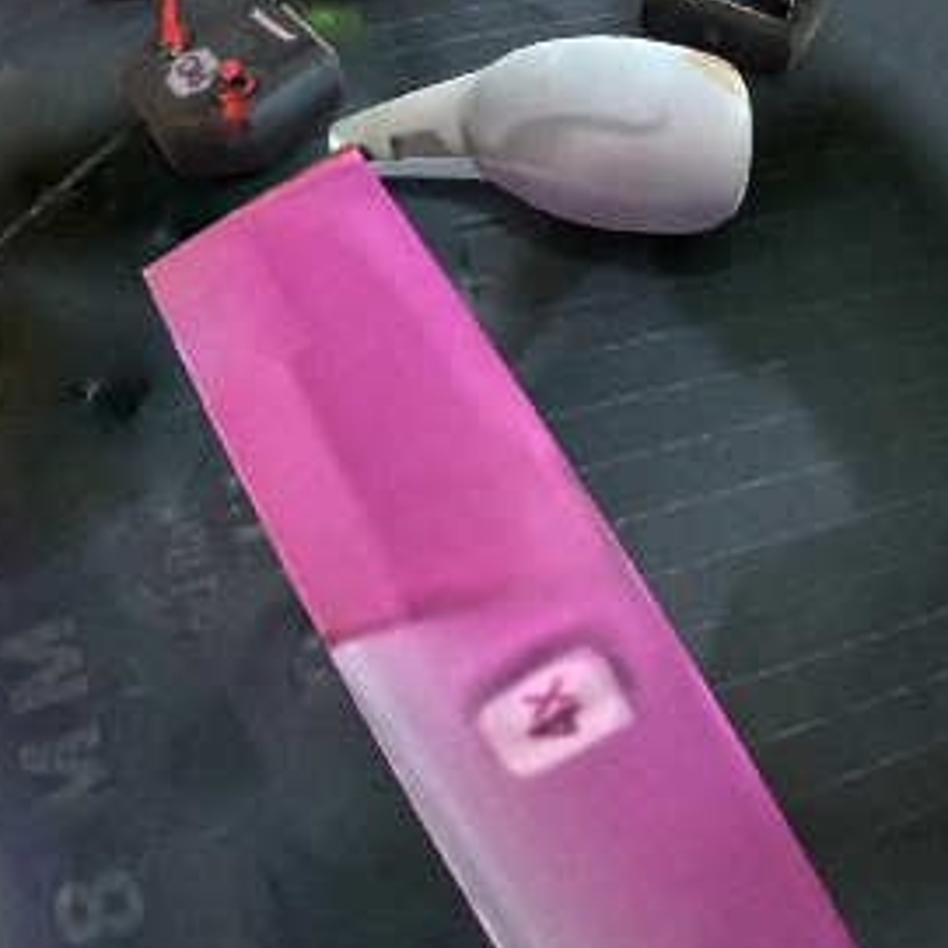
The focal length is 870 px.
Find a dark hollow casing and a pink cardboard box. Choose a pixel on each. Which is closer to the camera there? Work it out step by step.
Dark hollow casing: pixel (683, 12), depth ≈ 30.4 cm
Pink cardboard box: pixel (435, 442), depth ≈ 15.3 cm
Comparison: 15.3 < 30.4
Closer: pink cardboard box
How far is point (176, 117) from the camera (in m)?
0.279
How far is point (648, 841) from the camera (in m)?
0.137
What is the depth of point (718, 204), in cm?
26.0
